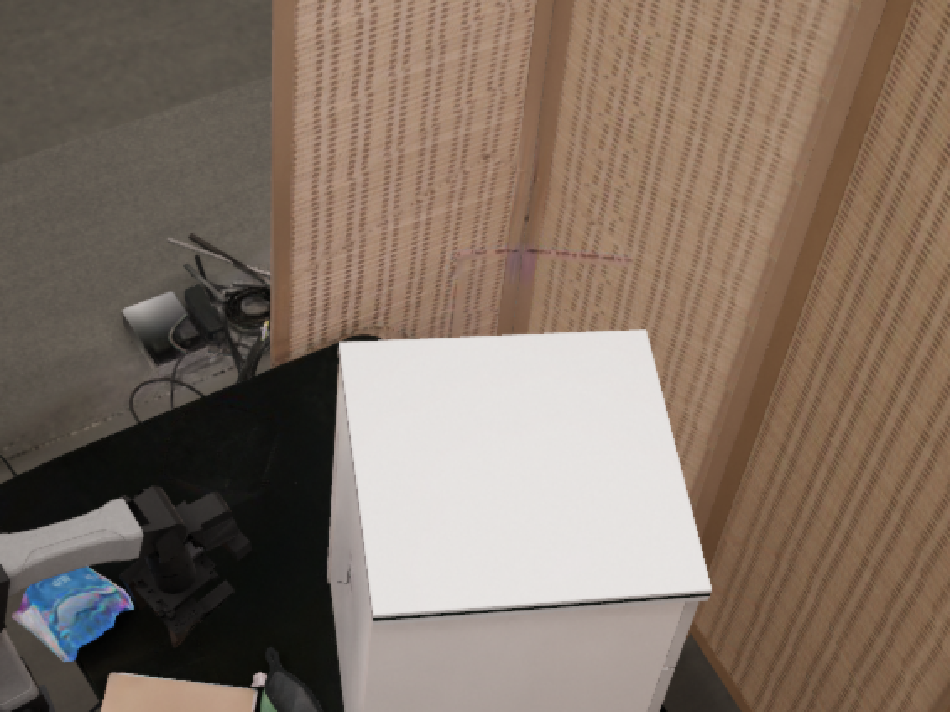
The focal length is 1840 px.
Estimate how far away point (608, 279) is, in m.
3.115
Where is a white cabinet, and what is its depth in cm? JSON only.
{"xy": [563, 654], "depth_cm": 222.9}
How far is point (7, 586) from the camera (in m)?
2.177
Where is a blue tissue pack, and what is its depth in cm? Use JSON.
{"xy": [83, 607], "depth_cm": 262.7}
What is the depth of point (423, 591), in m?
2.100
